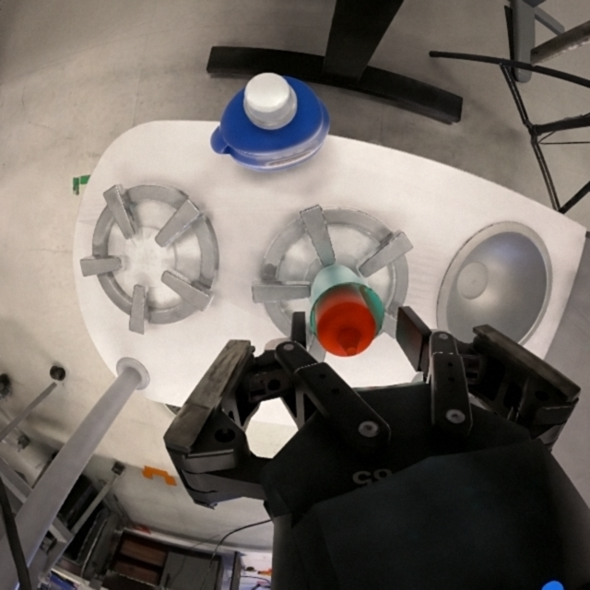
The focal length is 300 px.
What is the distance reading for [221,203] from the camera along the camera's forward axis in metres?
0.242

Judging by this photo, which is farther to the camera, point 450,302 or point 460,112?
point 460,112

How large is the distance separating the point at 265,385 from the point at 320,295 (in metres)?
0.081

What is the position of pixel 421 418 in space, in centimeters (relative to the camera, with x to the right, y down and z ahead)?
(3.8, 3.8, 8.0)

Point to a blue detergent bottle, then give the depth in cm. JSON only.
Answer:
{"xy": [301, 134], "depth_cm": 13.8}

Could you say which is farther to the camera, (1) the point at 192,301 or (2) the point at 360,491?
(1) the point at 192,301

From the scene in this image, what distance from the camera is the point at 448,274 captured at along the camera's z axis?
0.259 m

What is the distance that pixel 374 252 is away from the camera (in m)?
0.235

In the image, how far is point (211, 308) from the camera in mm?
275

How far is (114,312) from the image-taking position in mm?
278

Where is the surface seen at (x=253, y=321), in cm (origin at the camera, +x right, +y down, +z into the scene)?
(-3.8, 2.5, 27.9)

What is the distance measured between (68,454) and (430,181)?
1.255ft

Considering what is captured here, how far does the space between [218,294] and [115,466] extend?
1.234 meters

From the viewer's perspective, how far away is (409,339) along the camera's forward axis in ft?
0.486

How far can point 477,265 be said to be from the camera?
32.1 cm

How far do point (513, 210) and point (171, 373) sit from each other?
0.397 meters

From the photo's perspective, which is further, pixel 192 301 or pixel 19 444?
pixel 19 444

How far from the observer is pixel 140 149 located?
8.81 inches
